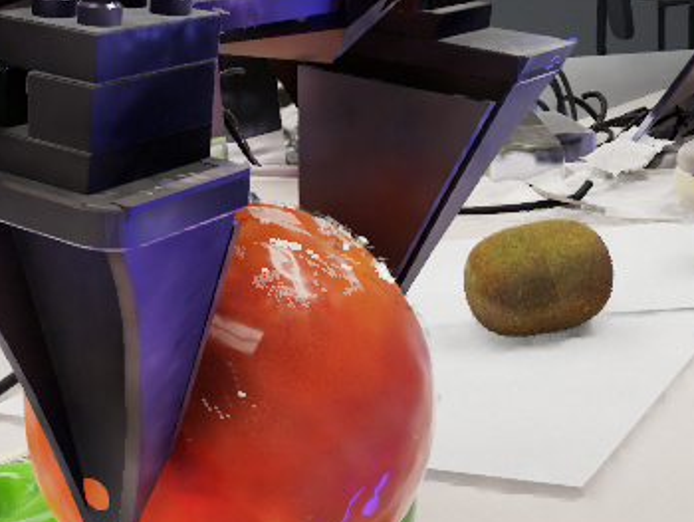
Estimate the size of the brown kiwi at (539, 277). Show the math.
True size ≈ 7.1 cm
Edges: (464, 292), (612, 263)
Size in pixels = sqrt((612 - 464)^2 + (292 - 263)^2) = 151 px
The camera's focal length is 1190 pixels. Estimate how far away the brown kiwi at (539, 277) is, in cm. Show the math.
Depth = focal length * true size / size in pixels = 1190 * 7.1 / 151 = 56.0 cm
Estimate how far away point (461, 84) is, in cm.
22.5
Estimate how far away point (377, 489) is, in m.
0.198
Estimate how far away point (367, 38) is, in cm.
23.3
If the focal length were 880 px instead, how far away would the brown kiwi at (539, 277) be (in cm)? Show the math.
Depth = focal length * true size / size in pixels = 880 * 7.1 / 151 = 41.4 cm
